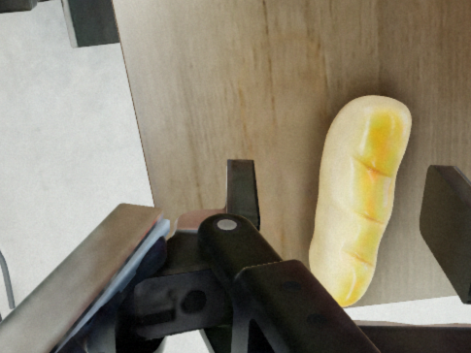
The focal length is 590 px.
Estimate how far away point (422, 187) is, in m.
0.272
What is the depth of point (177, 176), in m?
0.270
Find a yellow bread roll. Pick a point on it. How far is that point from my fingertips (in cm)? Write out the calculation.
Where the fingertips would meet: at (335, 187), depth: about 17.2 cm
Yellow bread roll: at (334, 250), depth: about 25.9 cm
Forward = object depth - fingertip depth = 25.9 - 17.2 = 8.7 cm
Right of the fingertips: about 1.6 cm
Down from the fingertips: about 3.2 cm
Distance = sqrt(forward^2 + right^2 + down^2) = sqrt(8.7^2 + 1.6^2 + 3.2^2) = 9.4 cm
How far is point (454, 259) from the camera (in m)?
0.146
